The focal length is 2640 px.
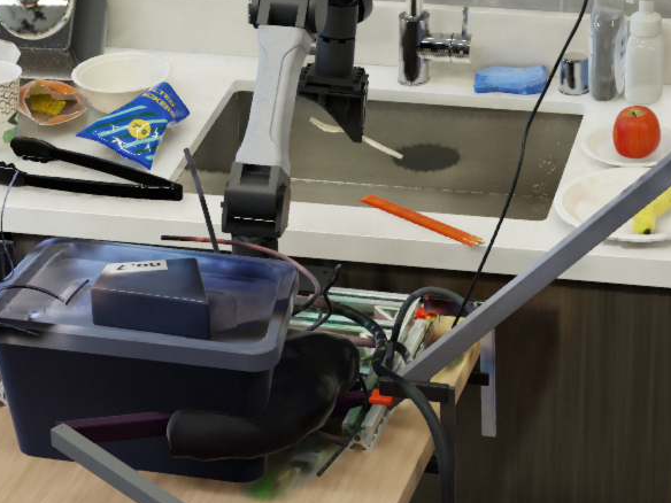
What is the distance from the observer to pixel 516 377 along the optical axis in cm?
371.6

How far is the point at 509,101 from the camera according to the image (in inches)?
160.02

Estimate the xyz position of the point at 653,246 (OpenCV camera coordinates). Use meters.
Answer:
(0.433, -0.007, 3.606)

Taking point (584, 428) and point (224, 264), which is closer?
point (224, 264)

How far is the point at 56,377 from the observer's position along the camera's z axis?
3125mm

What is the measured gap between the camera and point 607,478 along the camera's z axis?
12.326 ft

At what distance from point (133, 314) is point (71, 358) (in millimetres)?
90

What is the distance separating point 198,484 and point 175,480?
0.096 feet

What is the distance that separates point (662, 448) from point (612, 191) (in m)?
0.369

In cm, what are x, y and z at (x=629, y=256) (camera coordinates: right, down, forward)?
(39.7, 0.7, 358.1)

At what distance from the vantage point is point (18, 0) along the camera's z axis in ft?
13.260

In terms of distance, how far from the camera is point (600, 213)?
10.201ft

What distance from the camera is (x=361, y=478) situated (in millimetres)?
3141

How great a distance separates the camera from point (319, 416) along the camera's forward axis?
313.3 centimetres

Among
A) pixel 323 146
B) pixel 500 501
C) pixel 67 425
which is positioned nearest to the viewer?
pixel 67 425

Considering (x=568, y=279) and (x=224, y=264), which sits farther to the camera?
(x=568, y=279)

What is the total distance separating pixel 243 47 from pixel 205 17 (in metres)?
0.077

